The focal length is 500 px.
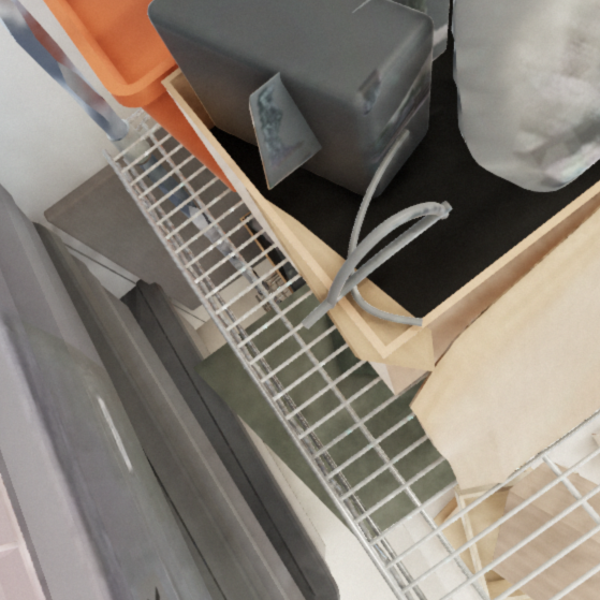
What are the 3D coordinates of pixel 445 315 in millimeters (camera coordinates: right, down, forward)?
(70, 7, 242)

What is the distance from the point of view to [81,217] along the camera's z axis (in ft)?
2.293

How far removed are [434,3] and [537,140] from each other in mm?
103

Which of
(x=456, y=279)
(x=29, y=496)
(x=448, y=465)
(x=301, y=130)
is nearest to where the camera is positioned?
(x=301, y=130)

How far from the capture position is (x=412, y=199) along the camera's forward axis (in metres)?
0.308

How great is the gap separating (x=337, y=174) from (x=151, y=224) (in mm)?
275

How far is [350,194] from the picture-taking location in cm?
31.7

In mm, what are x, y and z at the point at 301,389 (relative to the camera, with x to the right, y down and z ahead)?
(2, 138, 778)

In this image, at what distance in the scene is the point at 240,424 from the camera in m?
0.849

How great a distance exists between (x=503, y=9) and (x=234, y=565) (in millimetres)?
523

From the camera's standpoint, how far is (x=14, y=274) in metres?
0.466

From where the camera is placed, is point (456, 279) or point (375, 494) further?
point (375, 494)

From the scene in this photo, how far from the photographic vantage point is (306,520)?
1004 millimetres

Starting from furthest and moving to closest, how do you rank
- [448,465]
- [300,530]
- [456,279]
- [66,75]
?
[300,530] → [448,465] → [66,75] → [456,279]

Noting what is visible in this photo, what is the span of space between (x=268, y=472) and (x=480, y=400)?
62.1 centimetres

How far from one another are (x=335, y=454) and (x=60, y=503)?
0.482 m

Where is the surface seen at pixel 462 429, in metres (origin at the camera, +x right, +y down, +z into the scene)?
(0.087, 0.070, 0.271)

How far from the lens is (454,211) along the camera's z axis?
30.0cm

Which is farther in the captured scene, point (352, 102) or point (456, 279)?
point (456, 279)

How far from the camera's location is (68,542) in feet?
0.987

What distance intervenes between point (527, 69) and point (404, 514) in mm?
625

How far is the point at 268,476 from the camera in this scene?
806mm

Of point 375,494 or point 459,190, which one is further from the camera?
point 375,494
